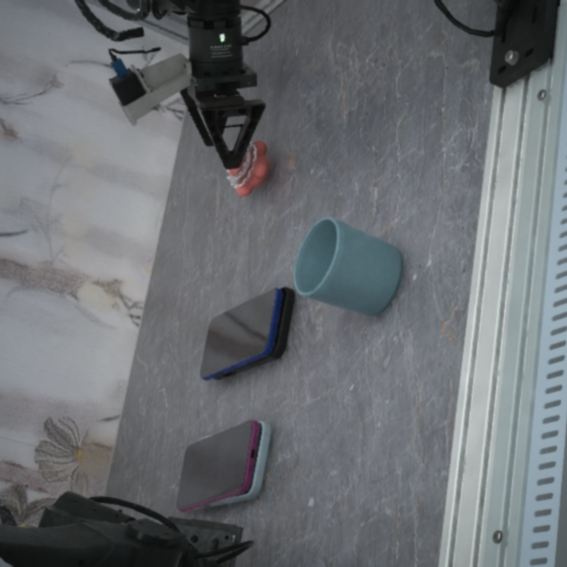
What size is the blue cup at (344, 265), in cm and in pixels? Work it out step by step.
Real span ≈ 9.8 cm
Endpoints: (299, 250), (400, 284)
Apparent span = √((400 − 299)² + (284 − 250)²) = 107 px
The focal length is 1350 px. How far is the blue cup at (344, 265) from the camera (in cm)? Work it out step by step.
Depth = focal length × real span / apparent span = 1350 × 9.8 / 107 = 123.6 cm
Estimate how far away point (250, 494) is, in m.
1.271
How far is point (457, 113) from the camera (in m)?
1.188
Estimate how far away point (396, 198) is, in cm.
123.3
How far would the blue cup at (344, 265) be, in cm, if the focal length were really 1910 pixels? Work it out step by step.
Depth = focal length × real span / apparent span = 1910 × 9.8 / 107 = 174.9 cm
